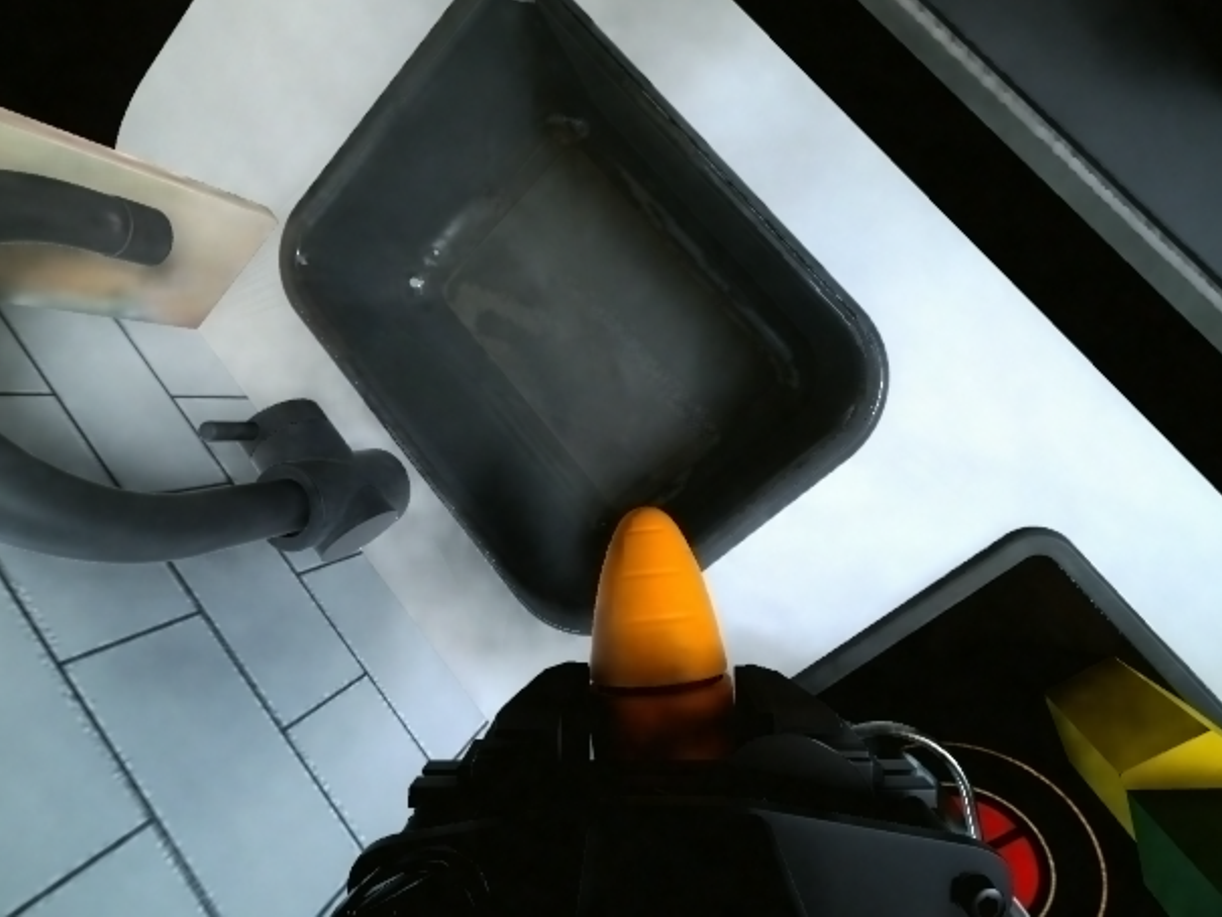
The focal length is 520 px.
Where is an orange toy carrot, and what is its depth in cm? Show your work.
Pixel: (635, 613)
Endpoints: (658, 508), (658, 694)
Size in the image = 694 - 508 = 186 px
Actual size ≈ 4.6 cm
Distance = focal length · actual size / size in the image = 520 · 4.6 / 186 = 12.9 cm
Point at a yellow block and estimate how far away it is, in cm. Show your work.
Pixel: (1142, 730)
Endpoints: (1114, 815), (1192, 709)
Size in the image = √((1192 - 1114)² + (815 - 709)²) = 132 px
Actual size ≈ 3.8 cm
Distance = focal length · actual size / size in the image = 520 · 3.8 / 132 = 15.0 cm
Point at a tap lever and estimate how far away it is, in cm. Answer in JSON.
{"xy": [289, 409], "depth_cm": 21.1}
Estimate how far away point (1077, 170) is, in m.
0.271
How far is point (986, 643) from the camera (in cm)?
18.1
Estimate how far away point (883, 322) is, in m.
0.185
